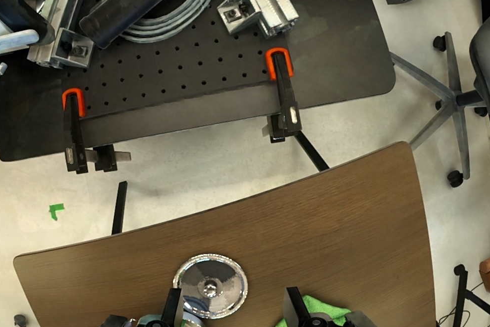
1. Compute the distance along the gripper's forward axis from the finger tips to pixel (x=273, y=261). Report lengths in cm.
18.8
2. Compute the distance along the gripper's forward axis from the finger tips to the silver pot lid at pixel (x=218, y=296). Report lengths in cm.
18.2
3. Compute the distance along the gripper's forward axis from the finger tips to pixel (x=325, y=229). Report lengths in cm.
19.2
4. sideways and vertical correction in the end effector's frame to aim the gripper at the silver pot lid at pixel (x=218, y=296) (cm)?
left by 1.1, then down by 11.9
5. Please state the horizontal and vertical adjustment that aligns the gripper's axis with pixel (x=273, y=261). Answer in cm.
right by 6.1, then down by 7.1
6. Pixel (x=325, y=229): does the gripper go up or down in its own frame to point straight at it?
down
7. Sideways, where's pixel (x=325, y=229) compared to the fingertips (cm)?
right by 12.9
